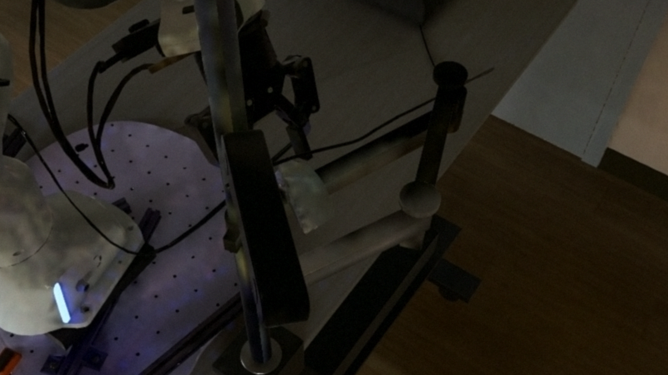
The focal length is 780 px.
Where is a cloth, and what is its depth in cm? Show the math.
Location: (292, 178)
Edge pixels: (288, 201), (323, 182)
Span in pixels = √((323 - 288)² + (201 - 182)²) = 40 px
Actual span ≈ 3.9 cm
Depth = focal length · actual span / span in pixels = 780 · 3.9 / 40 = 76.0 cm
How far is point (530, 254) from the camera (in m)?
2.384
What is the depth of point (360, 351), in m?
1.820
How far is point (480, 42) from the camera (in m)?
1.398
